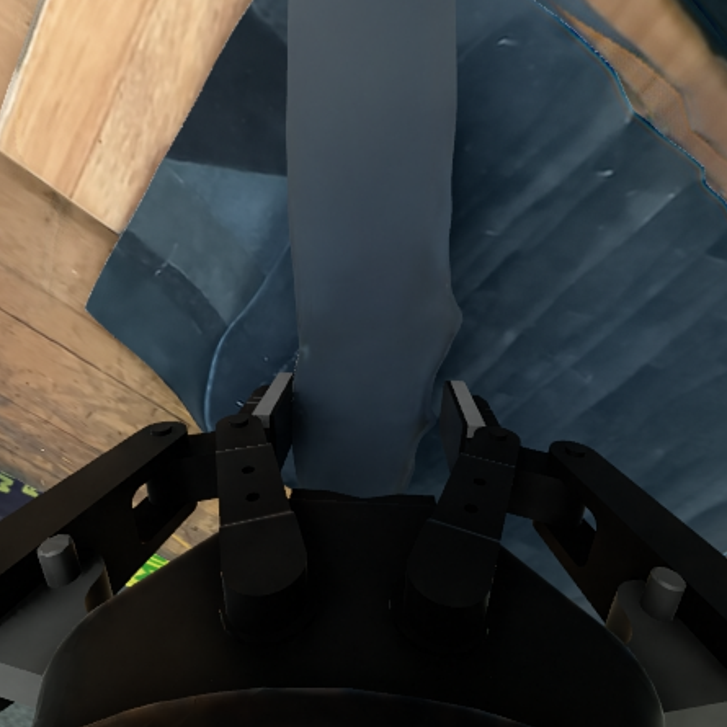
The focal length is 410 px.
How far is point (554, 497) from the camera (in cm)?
10.4
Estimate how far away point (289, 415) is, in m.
0.141
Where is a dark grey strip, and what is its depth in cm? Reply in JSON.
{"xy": [376, 103], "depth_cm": 11.6}
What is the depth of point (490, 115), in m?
0.152
